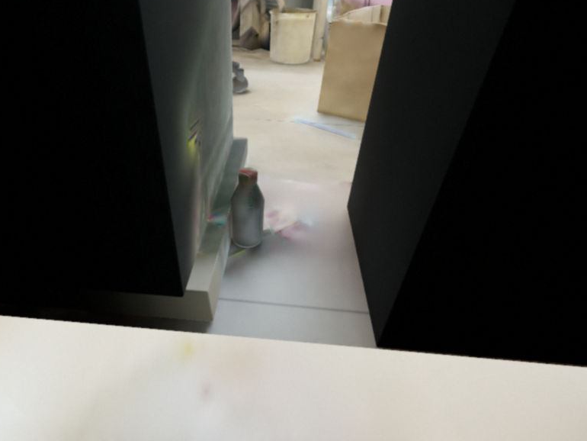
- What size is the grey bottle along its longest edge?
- End to end, the grey bottle spans about 129 mm.
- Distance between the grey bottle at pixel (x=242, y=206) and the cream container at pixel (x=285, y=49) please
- The estimated distance from the cream container at pixel (x=285, y=49) to the grey bottle at pixel (x=242, y=206) is 1223 mm.
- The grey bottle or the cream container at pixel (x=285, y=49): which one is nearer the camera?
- Looking at the grey bottle and the cream container at pixel (x=285, y=49), the camera sits closer to the grey bottle.
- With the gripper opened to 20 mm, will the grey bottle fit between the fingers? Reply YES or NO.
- NO
